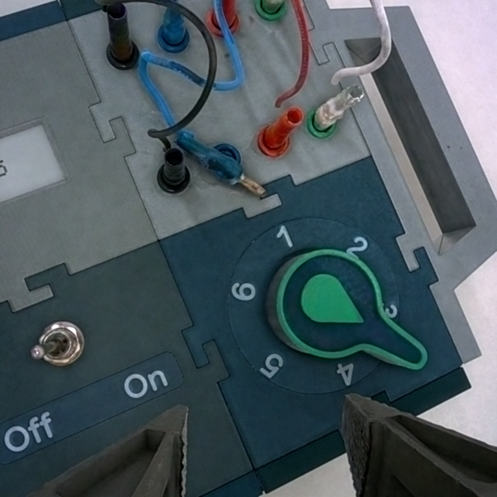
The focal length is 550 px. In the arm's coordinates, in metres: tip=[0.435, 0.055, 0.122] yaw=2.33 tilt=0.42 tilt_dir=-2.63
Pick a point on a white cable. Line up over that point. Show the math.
White cable: at (386, 53)
Going straight down, the gripper lands at: (227, 390)
Gap right in the image ≈ 0.047 m
Gap up in the image ≈ 0.114 m
Image right, in the arm's axes = (cos(yaw), sin(yaw)) = (cos(2.33), sin(2.33)) = (-0.688, 0.725)
Image up, in the arm's axes = (-sin(yaw), cos(yaw)) = (-0.725, -0.688)
Move = gap right × image right + gap up × image up = 0.047 × (-0.688, 0.725) + 0.114 × (-0.725, -0.688) = (-0.115, -0.044) m
Target = tip + move = (0.435, 0.055) + (-0.115, -0.044) = (0.320, 0.011) m
Length of the move = √((-0.115)² + (-0.044)²) = 0.123 m
Lined up before the move (within 0.02 m)? 0.123 ≥ 0.02, so no
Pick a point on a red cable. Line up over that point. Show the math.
Red cable: at (306, 46)
Going straight down, the gripper lands at: (227, 390)
Gap right in the image ≈ 0.019 m
Gap up in the image ≈ 0.114 m
Image right, in the arm's axes = (cos(yaw), sin(yaw)) = (cos(2.33), sin(2.33)) = (-0.688, 0.725)
Image up, in the arm's axes = (-sin(yaw), cos(yaw)) = (-0.725, -0.688)
Move = gap right × image right + gap up × image up = 0.019 × (-0.688, 0.725) + 0.114 × (-0.725, -0.688) = (-0.096, -0.065) m
Target = tip + move = (0.435, 0.055) + (-0.096, -0.065) = (0.339, -0.010) m
Length of the move = √((-0.096)² + (-0.065)²) = 0.116 m
Lined up before the move (within 0.02 m)? 0.116 ≥ 0.02, so no
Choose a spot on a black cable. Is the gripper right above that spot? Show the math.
Black cable: at (213, 54)
Going straight down, the gripper lands at: (227, 390)
Gap right in the image ≈ -0.011 m
Gap up in the image ≈ 0.106 m
Image right, in the arm's axes = (cos(yaw), sin(yaw)) = (cos(2.33), sin(2.33)) = (-0.688, 0.725)
Image up, in the arm's axes = (-sin(yaw), cos(yaw)) = (-0.725, -0.688)
Move = gap right × image right + gap up × image up = -0.011 × (-0.688, 0.725) + 0.106 × (-0.725, -0.688) = (-0.069, -0.081) m
Target = tip + move = (0.435, 0.055) + (-0.069, -0.081) = (0.366, -0.026) m
Length of the move = √((-0.069)² + (-0.081)²) = 0.106 m
Lined up (within 0.02 m)? 0.106 ≥ 0.02, so no
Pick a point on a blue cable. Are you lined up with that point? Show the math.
Blue cable: at (162, 106)
Going straight down, the gripper lands at: (227, 390)
Gap right in the image ≈ -0.026 m
Gap up in the image ≈ 0.110 m
Image right, in the arm's axes = (cos(yaw), sin(yaw)) = (cos(2.33), sin(2.33)) = (-0.688, 0.725)
Image up, in the arm's axes = (-sin(yaw), cos(yaw)) = (-0.725, -0.688)
Move = gap right × image right + gap up × image up = -0.026 × (-0.688, 0.725) + 0.110 × (-0.725, -0.688) = (-0.062, -0.095) m
Target = tip + move = (0.435, 0.055) + (-0.062, -0.095) = (0.373, -0.040) m
Length of the move = √((-0.062)² + (-0.095)²) = 0.113 m
Lined up (within 0.02 m)? 0.113 ≥ 0.02, so no
